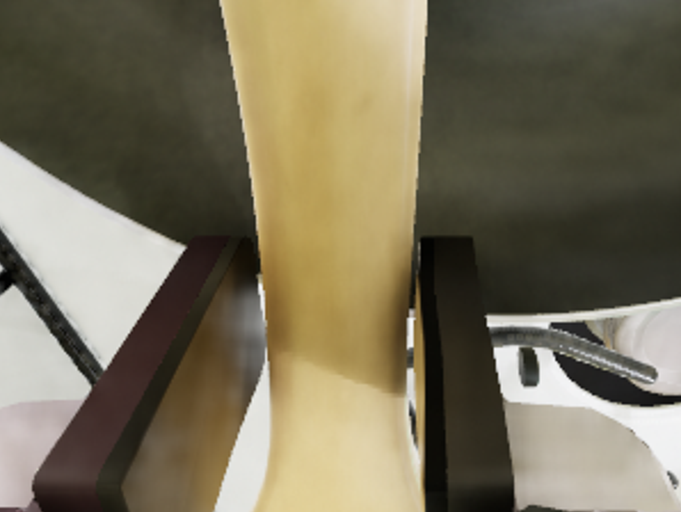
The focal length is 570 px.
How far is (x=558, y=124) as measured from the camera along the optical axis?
12.6 centimetres

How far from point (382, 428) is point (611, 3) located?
105 mm

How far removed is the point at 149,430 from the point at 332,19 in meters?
0.037

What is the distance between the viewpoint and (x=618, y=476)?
0.043m

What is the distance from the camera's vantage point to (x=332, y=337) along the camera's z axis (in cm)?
7.0

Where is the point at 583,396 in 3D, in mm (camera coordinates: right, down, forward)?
(111, 63, 251)

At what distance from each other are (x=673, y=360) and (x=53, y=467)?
23.3 centimetres

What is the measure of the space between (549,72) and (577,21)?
13 mm

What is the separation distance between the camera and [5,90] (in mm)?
104

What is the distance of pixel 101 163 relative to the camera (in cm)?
10.9

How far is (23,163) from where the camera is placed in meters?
0.103

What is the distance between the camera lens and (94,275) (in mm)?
213

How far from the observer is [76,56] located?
0.368 ft

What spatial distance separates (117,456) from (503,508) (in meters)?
0.029

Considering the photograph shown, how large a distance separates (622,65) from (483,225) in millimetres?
51

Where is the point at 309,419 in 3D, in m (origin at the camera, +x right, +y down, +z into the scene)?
(-0.003, 0.021, 0.079)

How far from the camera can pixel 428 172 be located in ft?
0.417

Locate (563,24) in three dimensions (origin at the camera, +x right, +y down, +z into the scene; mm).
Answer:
(52, -54, 120)
